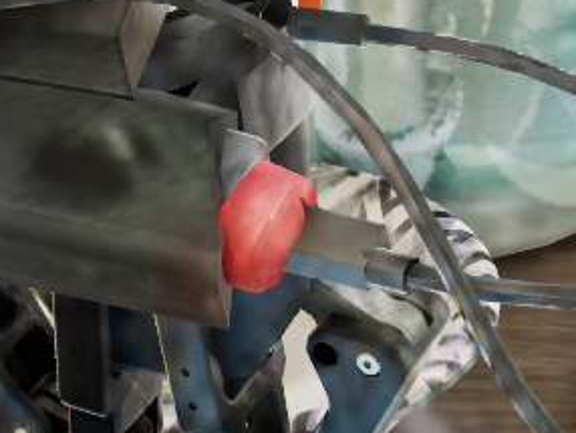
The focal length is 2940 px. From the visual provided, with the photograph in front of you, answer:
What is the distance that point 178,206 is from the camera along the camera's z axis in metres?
0.530

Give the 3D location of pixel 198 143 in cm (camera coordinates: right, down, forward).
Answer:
(-1.6, -1.3, 53.8)

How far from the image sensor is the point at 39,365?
71.5 cm

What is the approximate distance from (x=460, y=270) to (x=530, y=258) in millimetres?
398

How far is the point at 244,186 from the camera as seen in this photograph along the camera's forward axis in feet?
1.747

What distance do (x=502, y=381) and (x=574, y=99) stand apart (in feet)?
1.267

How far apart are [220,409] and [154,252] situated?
0.451ft

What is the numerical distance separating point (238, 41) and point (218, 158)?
0.239 ft

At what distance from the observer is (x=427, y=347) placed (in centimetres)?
64.5

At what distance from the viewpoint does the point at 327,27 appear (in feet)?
1.991

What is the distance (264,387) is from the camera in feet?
2.227

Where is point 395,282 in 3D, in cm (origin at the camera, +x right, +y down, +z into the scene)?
(1.9, 1.2, 52.5)

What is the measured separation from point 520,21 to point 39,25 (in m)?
0.314

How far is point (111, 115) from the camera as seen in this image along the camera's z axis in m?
0.546

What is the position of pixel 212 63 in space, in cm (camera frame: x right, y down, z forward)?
(-1.6, -3.2, 60.6)

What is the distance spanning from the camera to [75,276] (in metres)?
0.542

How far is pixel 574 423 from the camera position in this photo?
0.837 meters
